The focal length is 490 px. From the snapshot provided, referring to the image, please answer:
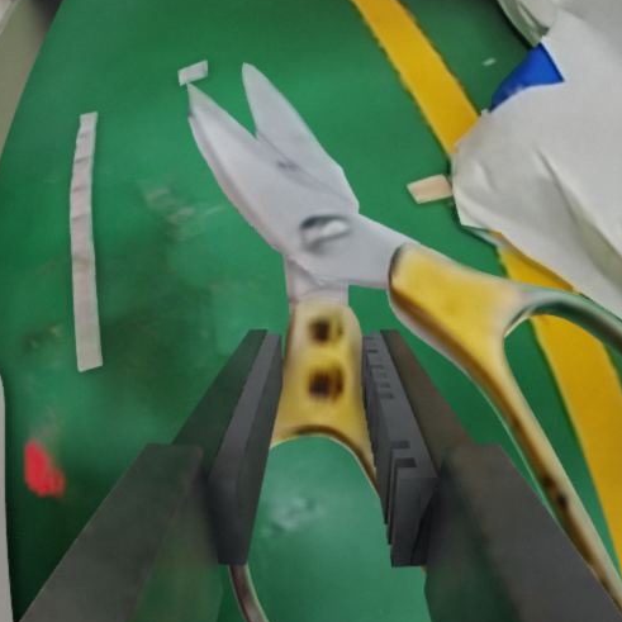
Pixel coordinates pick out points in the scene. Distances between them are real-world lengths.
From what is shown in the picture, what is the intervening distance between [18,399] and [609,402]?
43.6 cm

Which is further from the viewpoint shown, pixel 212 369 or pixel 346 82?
pixel 346 82

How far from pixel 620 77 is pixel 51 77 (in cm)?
57.6

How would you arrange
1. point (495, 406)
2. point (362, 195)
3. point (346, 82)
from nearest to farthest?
point (495, 406), point (362, 195), point (346, 82)

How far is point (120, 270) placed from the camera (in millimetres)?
360

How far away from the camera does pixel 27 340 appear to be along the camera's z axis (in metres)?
0.34

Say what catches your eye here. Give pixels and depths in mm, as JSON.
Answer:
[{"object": "yellow handled scissors", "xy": [318, 203], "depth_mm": 120}, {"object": "long strip", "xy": [81, 289], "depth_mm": 351}]

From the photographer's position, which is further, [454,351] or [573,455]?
[573,455]

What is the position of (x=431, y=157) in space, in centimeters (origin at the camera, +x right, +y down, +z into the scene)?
(10.2, -13.3, 39.9)

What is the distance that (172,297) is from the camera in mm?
349

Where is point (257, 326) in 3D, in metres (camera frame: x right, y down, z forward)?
(-0.037, 0.010, 0.337)

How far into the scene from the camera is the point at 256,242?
36.6 centimetres

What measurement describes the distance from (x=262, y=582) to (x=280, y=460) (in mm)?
78

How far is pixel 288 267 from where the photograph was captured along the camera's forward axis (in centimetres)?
11.4

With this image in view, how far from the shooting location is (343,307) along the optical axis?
10.6 cm

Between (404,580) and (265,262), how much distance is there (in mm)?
238

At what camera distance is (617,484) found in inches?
10.97

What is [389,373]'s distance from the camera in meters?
0.07
